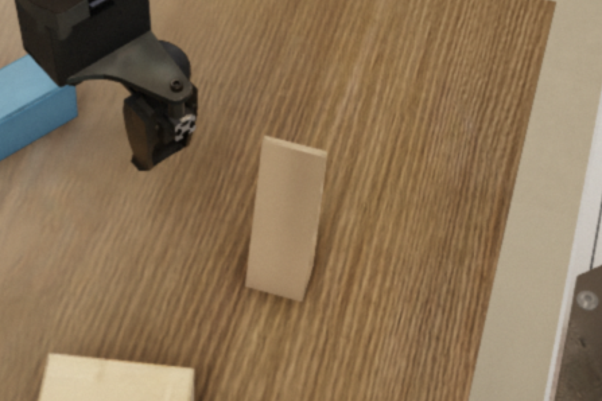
| camera-to-thin wooden triangle near column 292, row 199 distance | 597 millimetres |
| the thin wooden triangle near column 292, row 199 measured width | 29 millimetres |
| depth of the light wooden block near column 92, row 398 | 575 millimetres |
